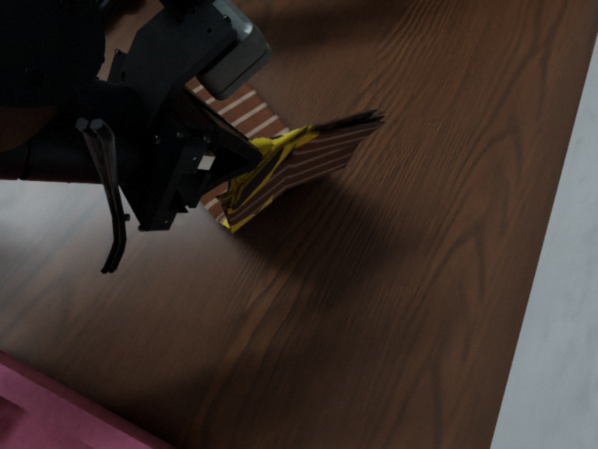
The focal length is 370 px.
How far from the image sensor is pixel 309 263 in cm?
49.1

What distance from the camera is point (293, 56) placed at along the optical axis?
0.584 meters

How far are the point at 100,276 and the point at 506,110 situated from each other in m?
0.663

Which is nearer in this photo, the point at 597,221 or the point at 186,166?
the point at 186,166

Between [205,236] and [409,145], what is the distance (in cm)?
33.4

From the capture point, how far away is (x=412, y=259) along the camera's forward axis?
20.16 inches

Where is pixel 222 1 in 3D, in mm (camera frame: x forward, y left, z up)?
(196, 41, 120)

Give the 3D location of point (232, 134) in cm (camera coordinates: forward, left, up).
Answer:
(23.6, 4.3, 5.8)

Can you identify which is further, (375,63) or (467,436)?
(375,63)

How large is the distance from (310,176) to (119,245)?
25.5cm

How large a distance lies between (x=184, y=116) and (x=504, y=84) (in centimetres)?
62.0

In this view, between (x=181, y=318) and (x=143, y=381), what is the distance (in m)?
0.080

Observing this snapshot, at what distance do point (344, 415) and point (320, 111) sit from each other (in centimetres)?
42.3

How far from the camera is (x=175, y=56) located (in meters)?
0.185

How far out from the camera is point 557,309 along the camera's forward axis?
45.9cm

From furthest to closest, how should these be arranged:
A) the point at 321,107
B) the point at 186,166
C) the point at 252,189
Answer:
the point at 321,107, the point at 252,189, the point at 186,166

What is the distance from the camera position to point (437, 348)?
481 mm

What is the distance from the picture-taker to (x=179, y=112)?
199mm

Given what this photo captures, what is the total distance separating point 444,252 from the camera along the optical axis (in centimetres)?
52.1

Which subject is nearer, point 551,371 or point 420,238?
point 551,371

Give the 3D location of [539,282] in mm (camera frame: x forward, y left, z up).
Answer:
(512, -338, -81)

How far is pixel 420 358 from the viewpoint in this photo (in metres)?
0.474

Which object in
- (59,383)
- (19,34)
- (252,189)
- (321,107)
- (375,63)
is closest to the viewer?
(19,34)
